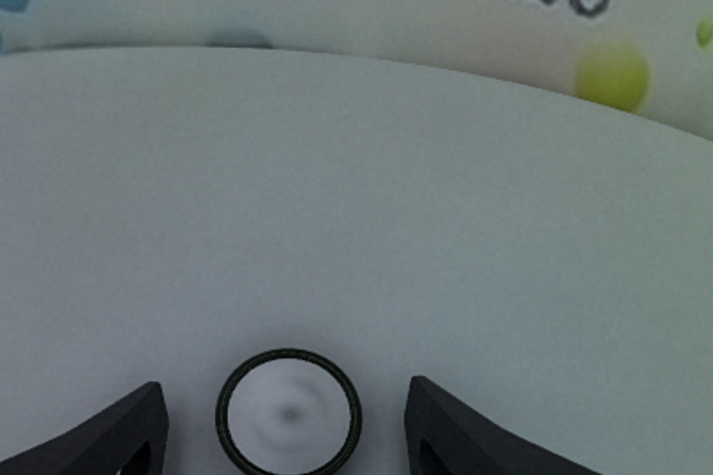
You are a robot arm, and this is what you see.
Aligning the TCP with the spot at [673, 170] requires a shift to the right.
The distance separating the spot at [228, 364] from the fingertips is 3 cm.
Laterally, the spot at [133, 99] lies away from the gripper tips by 8 cm to the left.
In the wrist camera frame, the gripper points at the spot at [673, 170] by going up.
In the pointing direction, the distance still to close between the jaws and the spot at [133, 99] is 13 cm.
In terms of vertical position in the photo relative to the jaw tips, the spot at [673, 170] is further up.
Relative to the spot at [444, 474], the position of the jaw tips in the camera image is higher.
